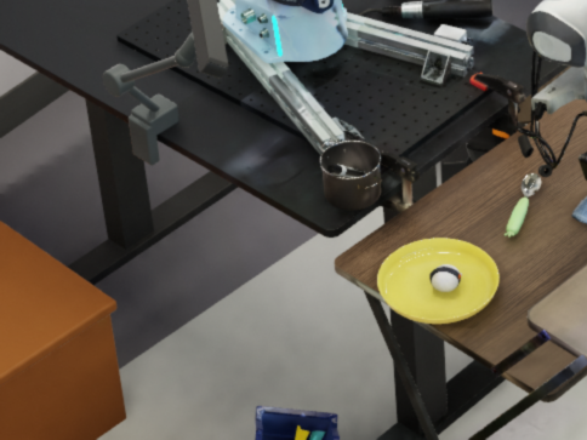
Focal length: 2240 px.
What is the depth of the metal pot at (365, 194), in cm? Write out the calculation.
Physical span ≈ 11.4 cm
Edge pixels: (351, 140), (351, 210)
Apparent span = 210 - 140 = 70 px
Distance = focal length · physical span / apparent span = 2240 · 11.4 / 70 = 364.8 cm
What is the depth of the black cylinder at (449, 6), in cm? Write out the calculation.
Physical span ≈ 17.8 cm
Edge pixels: (392, 6), (493, 6)
Apparent span = 493 - 392 = 101 px
Distance = focal length · physical span / apparent span = 2240 · 17.8 / 101 = 394.8 cm
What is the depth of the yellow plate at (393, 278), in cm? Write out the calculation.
Physical span ≈ 18.3 cm
Edge pixels: (377, 280), (498, 280)
Apparent span = 498 - 377 = 121 px
Distance = focal length · physical span / apparent span = 2240 · 18.3 / 121 = 338.8 cm
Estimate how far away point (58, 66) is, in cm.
385.1
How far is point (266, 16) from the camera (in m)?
3.721
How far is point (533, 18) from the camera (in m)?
3.305
